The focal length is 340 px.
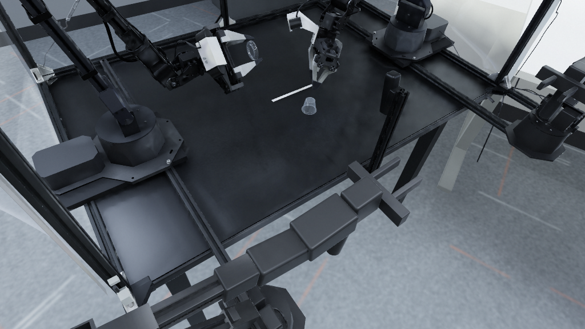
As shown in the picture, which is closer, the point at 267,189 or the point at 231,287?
the point at 231,287

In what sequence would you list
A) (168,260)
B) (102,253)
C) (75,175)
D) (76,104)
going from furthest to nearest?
1. (76,104)
2. (75,175)
3. (168,260)
4. (102,253)

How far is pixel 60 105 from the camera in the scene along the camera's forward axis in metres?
0.918

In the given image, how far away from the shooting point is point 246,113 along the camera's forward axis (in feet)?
3.095

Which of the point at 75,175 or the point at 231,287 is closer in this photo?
the point at 231,287

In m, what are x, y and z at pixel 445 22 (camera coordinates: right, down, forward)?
(0.540, -0.502, 1.196)

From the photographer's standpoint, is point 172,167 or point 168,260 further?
point 172,167

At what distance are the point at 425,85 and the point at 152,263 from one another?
0.927m

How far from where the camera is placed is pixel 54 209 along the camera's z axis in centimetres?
38.1

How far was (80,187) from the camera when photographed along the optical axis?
714 millimetres

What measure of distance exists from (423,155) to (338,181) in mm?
654

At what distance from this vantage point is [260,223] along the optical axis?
0.723 meters

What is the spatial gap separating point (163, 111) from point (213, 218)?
0.378 metres

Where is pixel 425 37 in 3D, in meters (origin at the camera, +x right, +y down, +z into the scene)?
(0.465, -0.443, 1.184)

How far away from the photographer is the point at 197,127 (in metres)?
0.896

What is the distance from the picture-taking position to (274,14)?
1.295 metres

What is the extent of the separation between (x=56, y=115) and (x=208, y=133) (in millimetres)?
385

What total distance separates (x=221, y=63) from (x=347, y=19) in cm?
33.9

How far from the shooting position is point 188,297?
0.326 meters

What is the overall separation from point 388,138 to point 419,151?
658 mm

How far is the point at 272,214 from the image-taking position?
2.422 ft

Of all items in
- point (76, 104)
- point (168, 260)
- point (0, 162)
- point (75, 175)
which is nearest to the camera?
point (0, 162)

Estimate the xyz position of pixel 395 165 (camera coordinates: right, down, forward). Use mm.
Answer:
(143, 2, 473)
